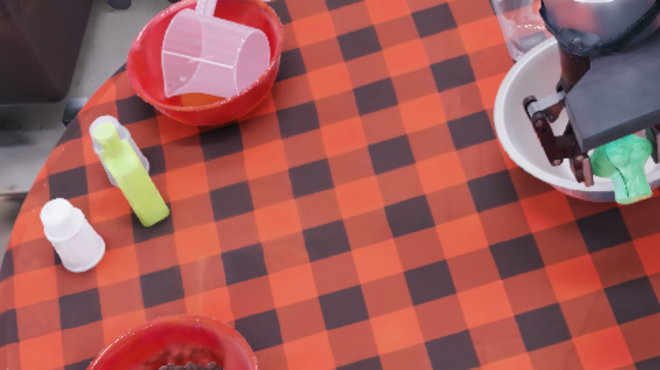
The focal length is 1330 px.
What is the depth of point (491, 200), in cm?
122.0
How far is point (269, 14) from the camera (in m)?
1.33
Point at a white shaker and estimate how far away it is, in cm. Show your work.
Location: (62, 228)
Endpoints: (53, 246), (88, 222)
Size in pixels = sqrt((88 - 53)**2 + (246 - 222)**2) = 42 px
Actual size ~ 3.9 cm
Depth = focal length * actual size / size in pixels = 1330 * 3.9 / 42 = 123.5 cm
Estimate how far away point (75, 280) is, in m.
1.26
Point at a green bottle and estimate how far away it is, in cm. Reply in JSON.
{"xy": [112, 149], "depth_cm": 120.4}
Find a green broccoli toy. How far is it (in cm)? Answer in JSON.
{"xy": [638, 149], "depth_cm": 103.3}
